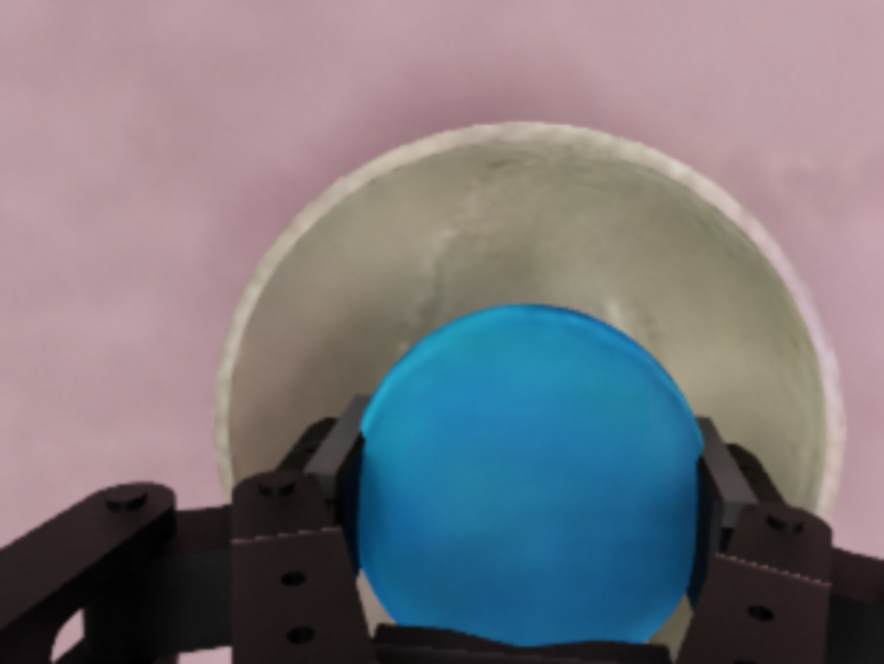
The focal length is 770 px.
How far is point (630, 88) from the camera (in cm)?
18.7
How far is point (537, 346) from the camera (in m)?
0.123
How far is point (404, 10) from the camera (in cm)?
18.6
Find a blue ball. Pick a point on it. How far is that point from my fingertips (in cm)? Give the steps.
Where the fingertips would meet: at (528, 462), depth: about 14.8 cm
Blue ball: at (534, 433), depth: about 11.3 cm
Forward = object depth - fingertip depth = 11.3 - 14.8 = -3.5 cm
Right of the fingertips: about 0.0 cm
Down from the fingertips: about -1.4 cm
Distance = sqrt(forward^2 + right^2 + down^2) = sqrt((-3.5)^2 + 0.0^2 + (-1.4)^2) = 3.8 cm
